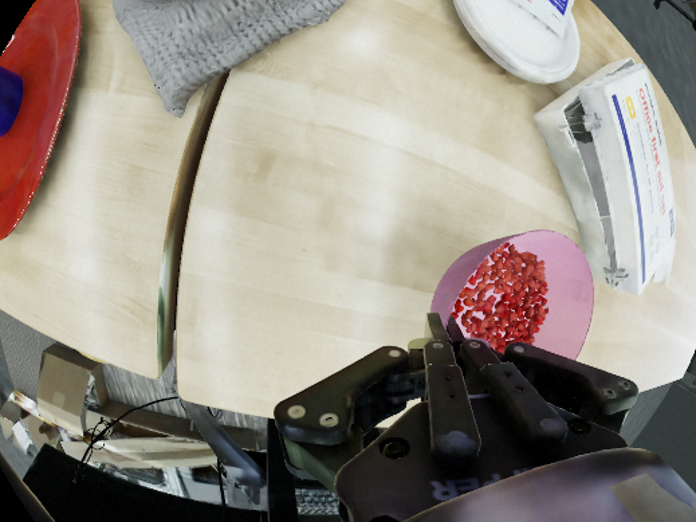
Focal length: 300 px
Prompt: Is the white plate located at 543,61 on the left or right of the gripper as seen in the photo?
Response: right

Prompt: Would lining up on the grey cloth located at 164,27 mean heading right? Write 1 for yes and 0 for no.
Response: 0

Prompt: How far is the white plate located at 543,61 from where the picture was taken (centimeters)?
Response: 22.4 centimeters

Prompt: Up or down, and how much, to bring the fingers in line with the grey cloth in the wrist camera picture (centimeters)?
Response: 20.7 centimeters up

